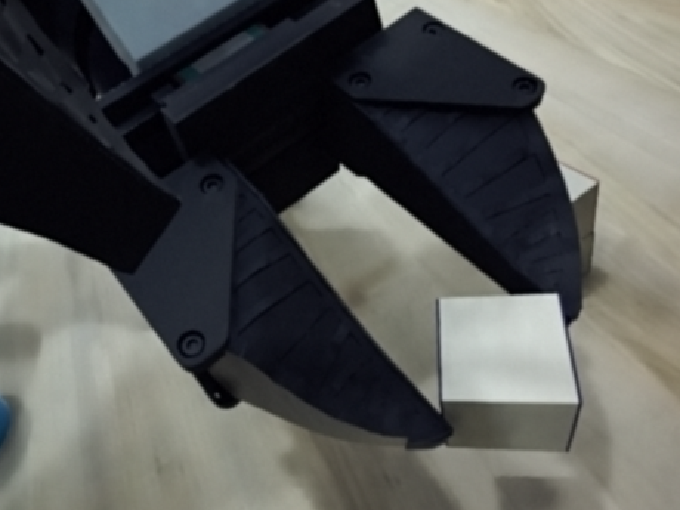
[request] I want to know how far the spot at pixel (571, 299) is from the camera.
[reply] ~14.8 cm
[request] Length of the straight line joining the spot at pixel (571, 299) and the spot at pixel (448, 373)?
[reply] ~4.1 cm
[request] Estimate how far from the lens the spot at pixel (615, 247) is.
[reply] ~27.7 cm
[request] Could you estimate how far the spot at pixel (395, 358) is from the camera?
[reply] ~26.6 cm
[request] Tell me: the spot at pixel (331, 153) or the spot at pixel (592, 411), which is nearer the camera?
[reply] the spot at pixel (331, 153)
